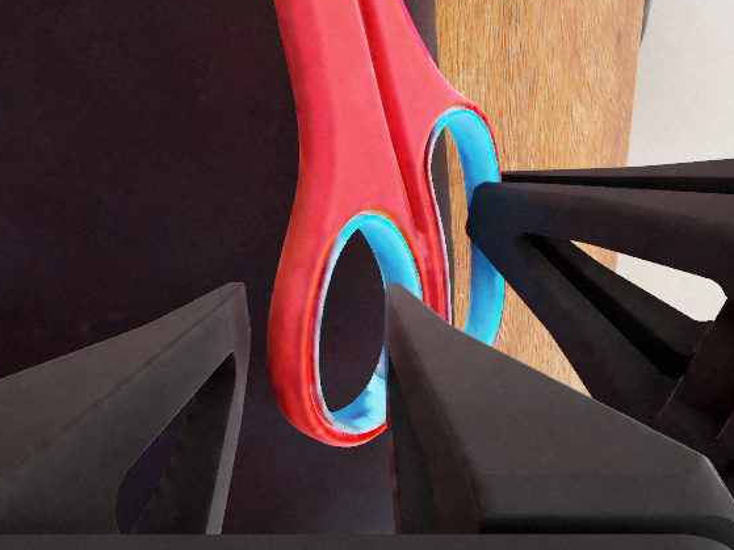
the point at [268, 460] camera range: 17 cm
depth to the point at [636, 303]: 15 cm
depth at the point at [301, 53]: 10 cm
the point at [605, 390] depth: 14 cm
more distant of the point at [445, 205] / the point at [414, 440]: The point at [445, 205]
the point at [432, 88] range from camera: 12 cm
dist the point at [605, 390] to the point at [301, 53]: 9 cm
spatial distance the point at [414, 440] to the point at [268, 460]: 8 cm
